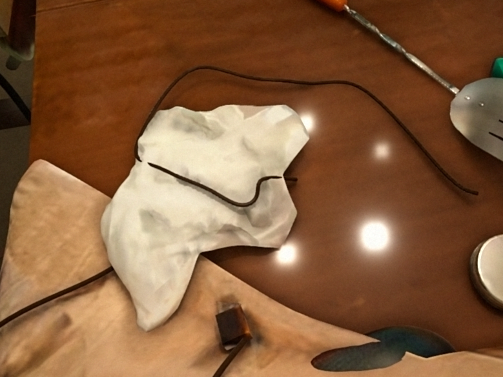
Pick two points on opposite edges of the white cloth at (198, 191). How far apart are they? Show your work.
Physical size ≈ 14.1 cm
Edges: (107, 252), (303, 123)
Size in pixels = sqrt((303 - 107)^2 + (252 - 123)^2) = 235 px
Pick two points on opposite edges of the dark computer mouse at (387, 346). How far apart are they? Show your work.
Physical size ≈ 6.9 cm
Edges: (311, 363), (439, 335)
Size in pixels = sqrt((439 - 311)^2 + (363 - 335)^2) = 131 px
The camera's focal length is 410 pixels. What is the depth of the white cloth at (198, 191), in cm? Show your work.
Distance from the camera = focal length * physical size / size in pixels = 410 * 14.1 / 235 = 24.6 cm
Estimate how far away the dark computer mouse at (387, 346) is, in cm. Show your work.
Distance from the camera = focal length * physical size / size in pixels = 410 * 6.9 / 131 = 21.6 cm
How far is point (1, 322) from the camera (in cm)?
23.0
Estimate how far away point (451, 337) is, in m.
0.236
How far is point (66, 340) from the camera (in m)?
0.232
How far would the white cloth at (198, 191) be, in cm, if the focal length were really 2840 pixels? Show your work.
Distance from the camera = focal length * physical size / size in pixels = 2840 * 14.1 / 235 = 170.4 cm
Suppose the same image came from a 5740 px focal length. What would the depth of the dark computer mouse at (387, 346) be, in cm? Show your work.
Distance from the camera = focal length * physical size / size in pixels = 5740 * 6.9 / 131 = 302.3 cm
